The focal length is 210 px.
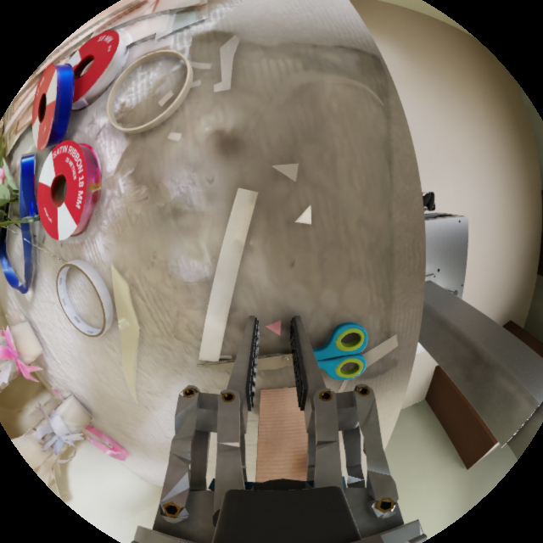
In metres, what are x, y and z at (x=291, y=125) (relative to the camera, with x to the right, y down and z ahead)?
(0.014, -0.100, 0.123)

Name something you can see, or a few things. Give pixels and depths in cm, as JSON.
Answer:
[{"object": "cream strip", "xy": [130, 355], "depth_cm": 18.1}, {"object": "bent white offcut", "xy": [227, 58], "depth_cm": 10.1}, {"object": "long white strip", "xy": [214, 338], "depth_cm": 16.8}, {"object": "cream wrapped bouquet", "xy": [72, 409], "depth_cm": 21.5}, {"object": "loose blue ribbon", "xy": [29, 261], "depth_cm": 13.9}, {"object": "thin beige ring", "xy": [111, 95], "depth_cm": 10.0}]

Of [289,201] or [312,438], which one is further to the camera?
[289,201]

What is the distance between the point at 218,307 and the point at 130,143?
15.3cm

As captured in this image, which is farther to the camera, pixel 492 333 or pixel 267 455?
pixel 492 333

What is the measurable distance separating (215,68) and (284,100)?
0.205 ft

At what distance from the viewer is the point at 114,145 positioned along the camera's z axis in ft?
0.40

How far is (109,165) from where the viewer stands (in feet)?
0.42

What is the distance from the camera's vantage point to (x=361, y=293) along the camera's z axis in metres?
0.16

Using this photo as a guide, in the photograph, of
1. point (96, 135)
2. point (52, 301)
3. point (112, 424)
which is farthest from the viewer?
point (112, 424)

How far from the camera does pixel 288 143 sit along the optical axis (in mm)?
127

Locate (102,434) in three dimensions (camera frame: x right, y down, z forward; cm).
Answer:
(-36.7, 35.4, 26.0)

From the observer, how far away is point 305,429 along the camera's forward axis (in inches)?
5.48

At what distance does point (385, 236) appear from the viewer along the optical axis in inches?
5.76

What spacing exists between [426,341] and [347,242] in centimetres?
55.2

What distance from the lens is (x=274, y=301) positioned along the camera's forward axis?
6.39 inches

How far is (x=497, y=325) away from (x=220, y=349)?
600 mm

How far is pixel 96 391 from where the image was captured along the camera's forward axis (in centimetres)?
21.4
